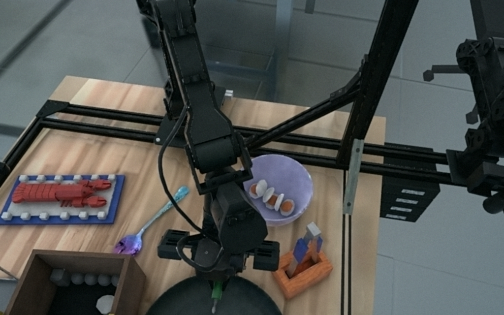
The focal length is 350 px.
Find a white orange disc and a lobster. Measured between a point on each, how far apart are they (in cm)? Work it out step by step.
White orange disc: at (289, 205), depth: about 70.0 cm
Lobster: at (65, 192), depth: about 70.9 cm
Difference across the image: about 45.1 cm
Depth difference = 70.9 - 70.0 = 0.9 cm
Distance = sqrt(difference across the image^2 + depth difference^2) = sqrt(45.1^2 + 0.9^2) = 45.1 cm
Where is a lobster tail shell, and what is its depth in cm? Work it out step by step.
Position in the image: (33, 195)
Edges: (23, 192), (55, 192)
Size in pixels = 55 - 23 = 32 px
Physical size: about 6.3 cm
Depth = focal length * physical size / size in pixels = 350 * 6.3 / 32 = 68.9 cm
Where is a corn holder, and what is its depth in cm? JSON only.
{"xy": [217, 296], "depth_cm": 56.9}
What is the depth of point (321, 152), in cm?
82.2
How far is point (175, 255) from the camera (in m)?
0.531
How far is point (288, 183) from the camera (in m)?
0.744
